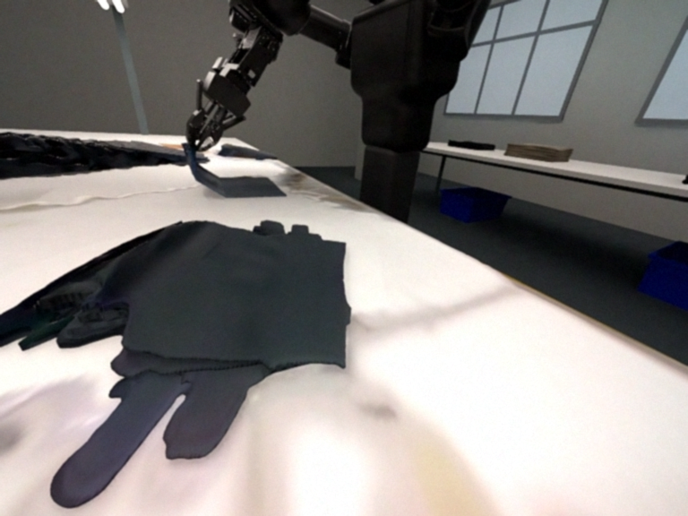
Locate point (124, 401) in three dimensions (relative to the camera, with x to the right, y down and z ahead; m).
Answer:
(-0.150, 0.099, 0.189)

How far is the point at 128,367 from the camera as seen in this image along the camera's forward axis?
0.205 meters

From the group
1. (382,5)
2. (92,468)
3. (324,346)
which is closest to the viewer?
(92,468)

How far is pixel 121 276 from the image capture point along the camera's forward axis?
26.7cm

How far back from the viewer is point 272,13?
521 millimetres

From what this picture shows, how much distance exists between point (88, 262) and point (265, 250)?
7.94 inches

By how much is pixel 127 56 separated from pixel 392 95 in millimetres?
1746

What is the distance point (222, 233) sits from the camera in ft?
1.307

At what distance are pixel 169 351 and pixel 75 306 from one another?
124 mm

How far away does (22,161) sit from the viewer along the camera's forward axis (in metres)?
0.709

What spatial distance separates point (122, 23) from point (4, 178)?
147.5cm

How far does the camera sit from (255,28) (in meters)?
0.519

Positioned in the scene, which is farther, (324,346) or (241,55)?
(241,55)

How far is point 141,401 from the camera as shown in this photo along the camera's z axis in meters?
0.190

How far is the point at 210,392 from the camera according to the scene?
0.197 m

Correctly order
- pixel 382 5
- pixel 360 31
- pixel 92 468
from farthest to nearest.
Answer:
pixel 360 31 > pixel 382 5 > pixel 92 468

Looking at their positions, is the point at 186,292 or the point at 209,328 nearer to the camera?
the point at 209,328

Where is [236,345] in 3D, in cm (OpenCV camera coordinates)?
(-9.0, 7.3, 22.8)

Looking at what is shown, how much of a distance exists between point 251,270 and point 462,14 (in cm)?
68.1

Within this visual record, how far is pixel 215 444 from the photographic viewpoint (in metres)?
0.167

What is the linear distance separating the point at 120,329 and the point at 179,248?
0.384ft

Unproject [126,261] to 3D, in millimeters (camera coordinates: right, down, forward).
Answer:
(-223, 3, 283)

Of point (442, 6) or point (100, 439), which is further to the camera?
point (442, 6)
